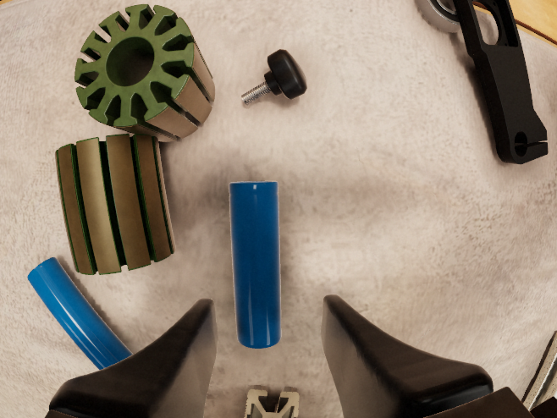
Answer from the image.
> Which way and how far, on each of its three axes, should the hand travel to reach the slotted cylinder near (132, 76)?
49 mm left / 92 mm up / 5 mm forward
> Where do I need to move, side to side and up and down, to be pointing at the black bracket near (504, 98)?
111 mm right / 92 mm up
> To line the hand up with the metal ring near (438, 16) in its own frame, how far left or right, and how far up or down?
82 mm right / 130 mm up
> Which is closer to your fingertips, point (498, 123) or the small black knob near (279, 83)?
The small black knob near (279, 83)
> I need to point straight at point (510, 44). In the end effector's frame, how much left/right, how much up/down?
129 mm right / 124 mm up
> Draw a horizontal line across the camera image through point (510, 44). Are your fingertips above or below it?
Below
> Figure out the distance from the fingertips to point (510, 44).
About 180 mm
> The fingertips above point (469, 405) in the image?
Yes
